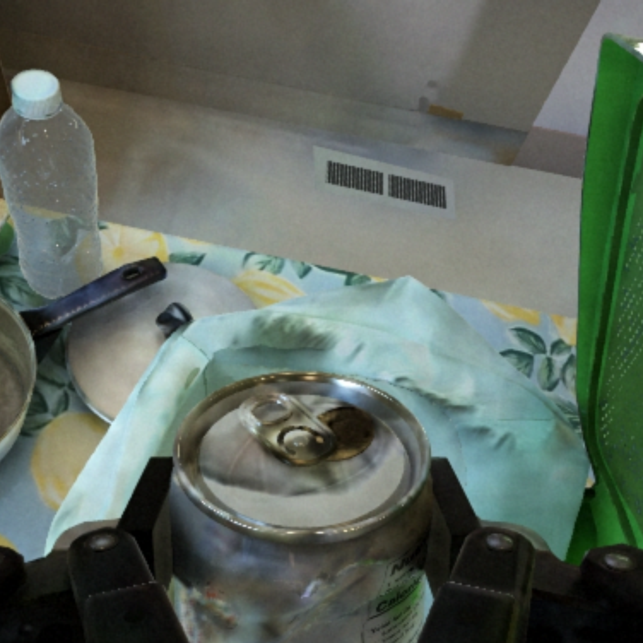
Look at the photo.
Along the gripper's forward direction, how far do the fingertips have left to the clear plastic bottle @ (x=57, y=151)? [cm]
32.1cm

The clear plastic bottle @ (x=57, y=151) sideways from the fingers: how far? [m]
Left by 0.150m

